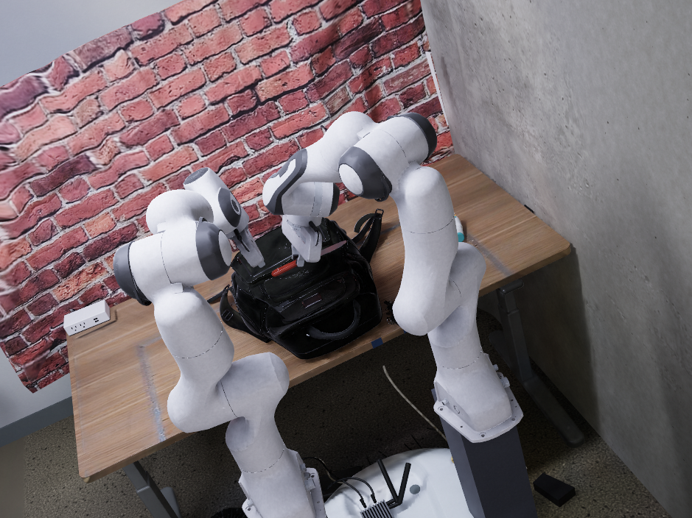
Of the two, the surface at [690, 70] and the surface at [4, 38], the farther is the surface at [4, 38].
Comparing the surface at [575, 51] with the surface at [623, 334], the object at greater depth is the surface at [623, 334].
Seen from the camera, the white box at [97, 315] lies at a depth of 2.58 meters.
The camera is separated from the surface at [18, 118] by 2.28 meters.
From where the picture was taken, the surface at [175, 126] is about 2.48 meters away.
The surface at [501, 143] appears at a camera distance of 2.46 meters.
